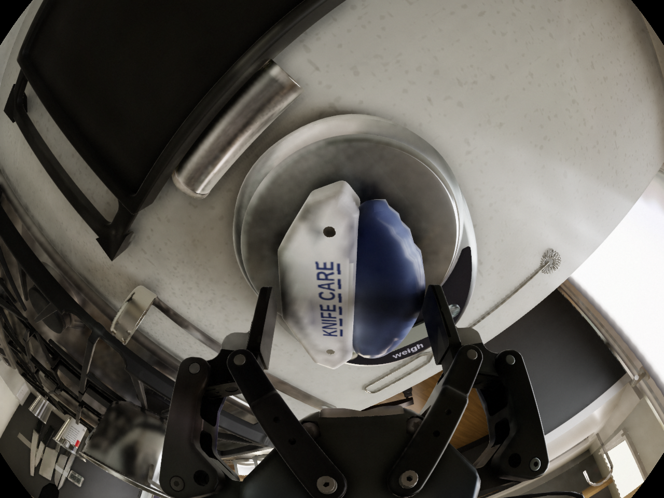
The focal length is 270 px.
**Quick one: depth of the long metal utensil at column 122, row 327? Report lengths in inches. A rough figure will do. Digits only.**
6

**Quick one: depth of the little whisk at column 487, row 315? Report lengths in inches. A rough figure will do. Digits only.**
9

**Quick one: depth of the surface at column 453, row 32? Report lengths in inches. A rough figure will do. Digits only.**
5

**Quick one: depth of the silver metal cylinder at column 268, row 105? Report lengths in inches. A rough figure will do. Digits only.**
5

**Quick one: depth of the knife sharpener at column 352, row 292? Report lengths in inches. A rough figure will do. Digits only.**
5

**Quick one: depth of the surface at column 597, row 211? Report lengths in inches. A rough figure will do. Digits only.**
7

